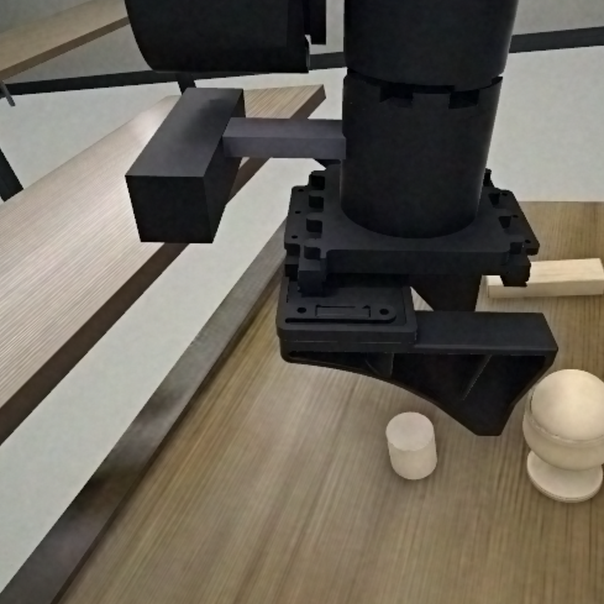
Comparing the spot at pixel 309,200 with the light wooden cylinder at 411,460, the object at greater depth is the light wooden cylinder at 411,460.
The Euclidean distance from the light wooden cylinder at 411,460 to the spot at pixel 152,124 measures forty-three centimetres.
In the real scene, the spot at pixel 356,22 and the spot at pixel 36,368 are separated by twenty-two centimetres, point to point.
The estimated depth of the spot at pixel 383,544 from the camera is thirty-one centimetres.
